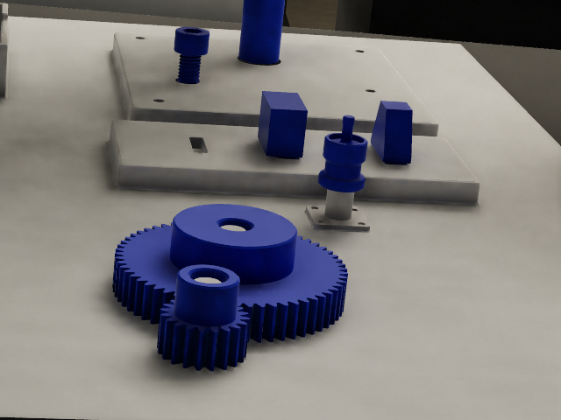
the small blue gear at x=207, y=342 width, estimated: 22 millimeters
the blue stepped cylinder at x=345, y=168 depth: 515 millimeters
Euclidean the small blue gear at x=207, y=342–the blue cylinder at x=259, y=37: 271 millimeters
